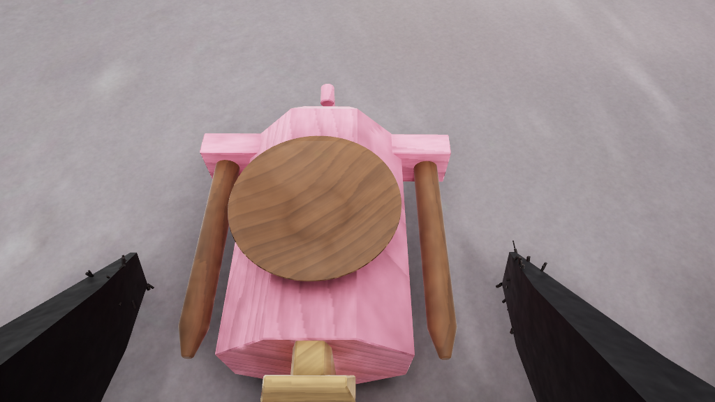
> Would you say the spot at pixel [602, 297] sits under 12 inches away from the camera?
Yes
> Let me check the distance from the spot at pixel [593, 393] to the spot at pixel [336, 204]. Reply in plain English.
About 2.4 inches, straight-line.
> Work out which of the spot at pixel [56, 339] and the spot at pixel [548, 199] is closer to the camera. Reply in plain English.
The spot at pixel [56, 339] is closest.
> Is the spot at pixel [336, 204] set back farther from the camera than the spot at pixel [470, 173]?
No
